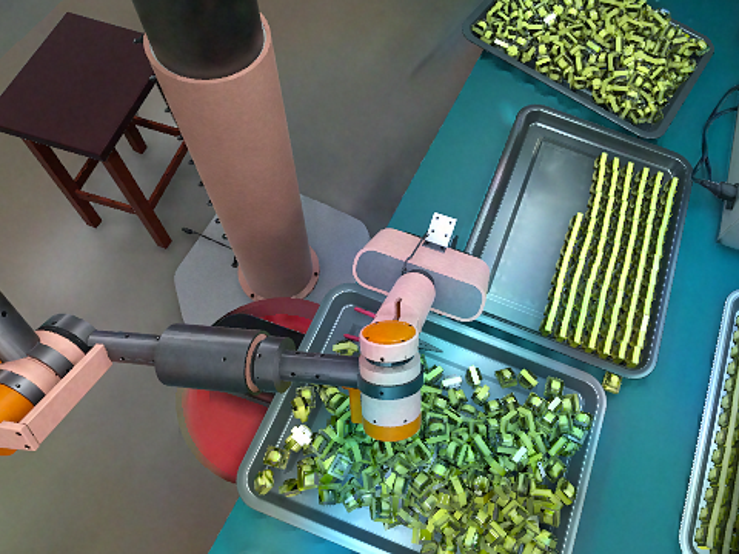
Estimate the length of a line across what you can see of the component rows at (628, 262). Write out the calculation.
True span ≈ 11.9 cm
Opposite edges: (576, 250), (658, 270)
Span in pixels = √((658 - 576)² + (270 - 250)²) = 84 px
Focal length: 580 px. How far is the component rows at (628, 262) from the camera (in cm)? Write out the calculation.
Depth = focal length · true span / span in pixels = 580 · 11.9 / 84 = 82.2 cm
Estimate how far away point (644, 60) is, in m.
0.997
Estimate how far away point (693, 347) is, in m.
0.814
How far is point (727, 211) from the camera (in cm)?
88.7
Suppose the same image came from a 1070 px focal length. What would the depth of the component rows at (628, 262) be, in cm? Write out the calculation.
Depth = focal length · true span / span in pixels = 1070 · 11.9 / 84 = 151.6 cm
